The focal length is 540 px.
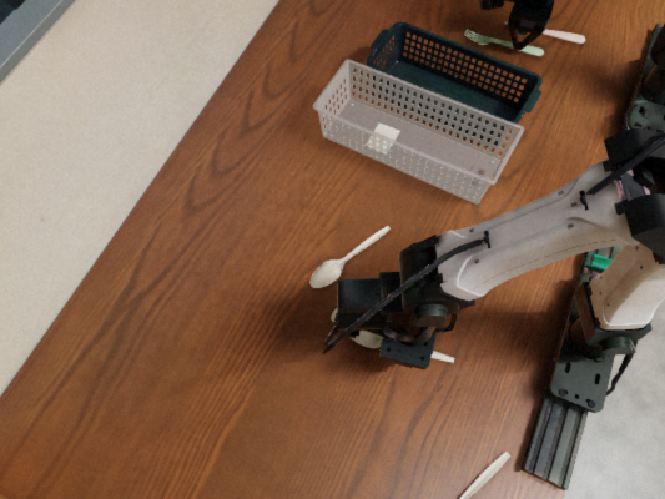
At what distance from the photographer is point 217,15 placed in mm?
995

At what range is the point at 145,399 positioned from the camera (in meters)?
0.818

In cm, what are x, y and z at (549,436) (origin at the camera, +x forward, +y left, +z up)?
(76.5, -29.9, -25.7)

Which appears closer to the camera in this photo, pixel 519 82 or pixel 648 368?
pixel 519 82

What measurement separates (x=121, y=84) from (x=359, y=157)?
424mm

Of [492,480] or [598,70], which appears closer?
[492,480]

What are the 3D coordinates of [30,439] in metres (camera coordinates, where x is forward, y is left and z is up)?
(0.795, 0.451, -0.284)

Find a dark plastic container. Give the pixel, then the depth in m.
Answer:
(457,90), 1.061 m

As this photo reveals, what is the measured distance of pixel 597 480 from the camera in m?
1.434

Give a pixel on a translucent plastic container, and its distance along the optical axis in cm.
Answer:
[449,157], 99.2 cm

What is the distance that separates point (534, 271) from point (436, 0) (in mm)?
645

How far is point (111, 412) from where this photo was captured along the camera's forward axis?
0.811m

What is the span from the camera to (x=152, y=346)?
85.5 cm

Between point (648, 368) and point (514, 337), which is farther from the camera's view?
point (648, 368)

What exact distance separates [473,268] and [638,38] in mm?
876

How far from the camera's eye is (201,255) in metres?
0.924

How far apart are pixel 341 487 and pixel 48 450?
0.435 metres

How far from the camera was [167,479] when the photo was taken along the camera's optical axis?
767 millimetres

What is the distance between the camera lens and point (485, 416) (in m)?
0.797
